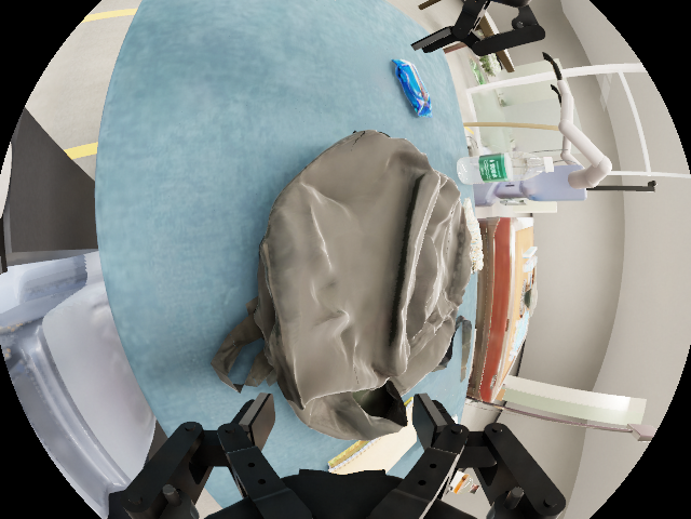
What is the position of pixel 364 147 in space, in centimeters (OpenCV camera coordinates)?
(1.8, -10.4, 21.2)

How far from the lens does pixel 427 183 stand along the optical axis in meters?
0.229

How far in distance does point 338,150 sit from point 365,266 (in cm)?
11.6

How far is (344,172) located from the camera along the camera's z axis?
217mm

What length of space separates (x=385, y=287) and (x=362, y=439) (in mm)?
211

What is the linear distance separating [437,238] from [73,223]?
0.585 m

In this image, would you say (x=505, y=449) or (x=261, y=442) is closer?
(x=505, y=449)

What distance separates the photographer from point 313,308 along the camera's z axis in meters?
0.172

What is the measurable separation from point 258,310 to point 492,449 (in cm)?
19.8

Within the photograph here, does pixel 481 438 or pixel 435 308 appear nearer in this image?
pixel 481 438

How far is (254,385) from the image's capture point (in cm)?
21.1

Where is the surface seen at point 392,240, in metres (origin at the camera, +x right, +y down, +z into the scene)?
(0.050, -0.020, 0.257)

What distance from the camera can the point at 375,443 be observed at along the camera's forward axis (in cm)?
33.1

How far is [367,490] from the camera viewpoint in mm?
54

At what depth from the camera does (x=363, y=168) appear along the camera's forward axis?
0.222 metres

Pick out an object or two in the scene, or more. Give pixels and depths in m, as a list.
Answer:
- clear water bottle (479, 167): 0.445 m
- blue snack packet (415, 88): 0.347 m
- backpack (391, 248): 0.258 m

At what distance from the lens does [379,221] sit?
24.6 cm

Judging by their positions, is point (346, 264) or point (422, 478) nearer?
point (422, 478)
